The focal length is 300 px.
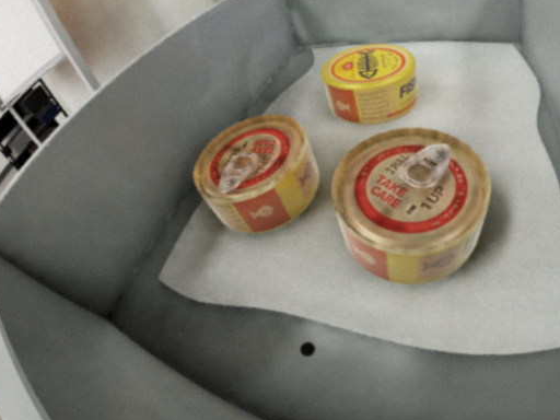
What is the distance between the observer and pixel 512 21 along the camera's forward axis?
202mm

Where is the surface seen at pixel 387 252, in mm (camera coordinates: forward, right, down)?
(112, 41, 17)

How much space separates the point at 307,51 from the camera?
335 mm

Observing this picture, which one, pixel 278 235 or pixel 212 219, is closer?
pixel 278 235

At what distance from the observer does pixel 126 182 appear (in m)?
0.19

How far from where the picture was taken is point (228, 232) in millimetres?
192

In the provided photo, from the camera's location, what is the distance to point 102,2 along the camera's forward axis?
2.463 ft

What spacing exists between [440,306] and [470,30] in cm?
29.0

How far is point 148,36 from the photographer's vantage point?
814 mm

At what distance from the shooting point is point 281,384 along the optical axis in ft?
0.41

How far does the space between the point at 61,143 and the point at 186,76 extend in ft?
0.36

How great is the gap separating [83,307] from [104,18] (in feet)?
3.63

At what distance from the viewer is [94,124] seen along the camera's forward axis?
0.512 ft

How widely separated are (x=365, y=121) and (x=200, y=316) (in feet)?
0.56

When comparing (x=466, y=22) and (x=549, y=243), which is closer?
(x=549, y=243)

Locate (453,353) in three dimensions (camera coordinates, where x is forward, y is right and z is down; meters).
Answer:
(0.106, 0.073, 0.063)

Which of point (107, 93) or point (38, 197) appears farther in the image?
point (107, 93)
